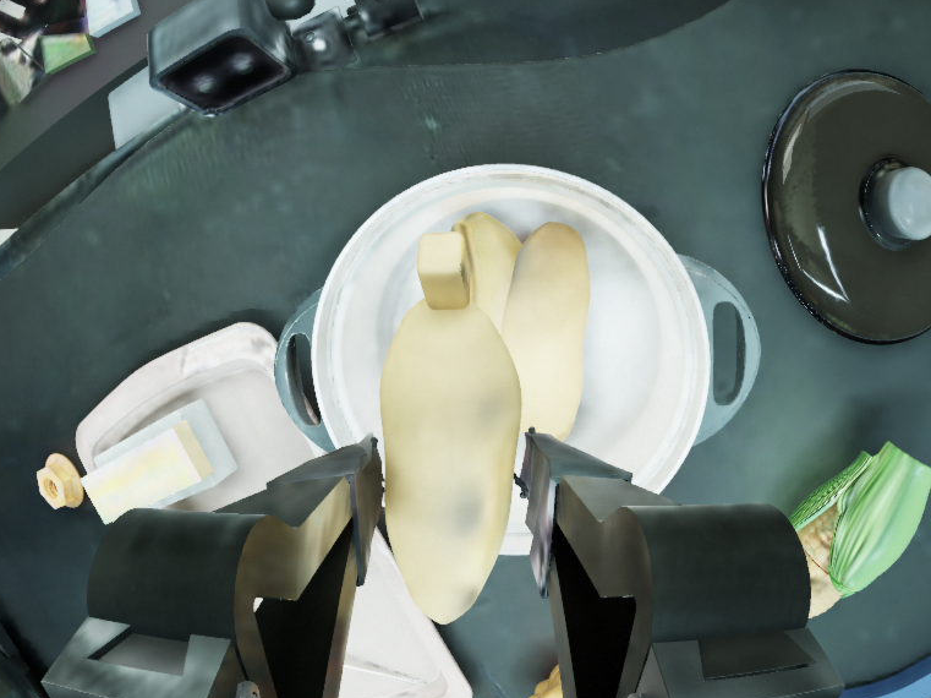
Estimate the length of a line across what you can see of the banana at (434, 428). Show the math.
True size ≈ 2.9 cm
Endpoints: (383, 431), (519, 424)
Apparent size = √((519 − 383)² + (431 − 424)²) = 136 px
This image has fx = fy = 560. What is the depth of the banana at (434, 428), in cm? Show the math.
Depth = focal length × true size / apparent size = 560 × 2.9 / 136 = 11.9 cm
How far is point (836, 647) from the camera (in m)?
0.221
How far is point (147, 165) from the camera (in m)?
0.218
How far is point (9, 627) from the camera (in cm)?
33.8
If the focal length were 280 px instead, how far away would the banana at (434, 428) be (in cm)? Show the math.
Depth = focal length × true size / apparent size = 280 × 2.9 / 136 = 6.0 cm
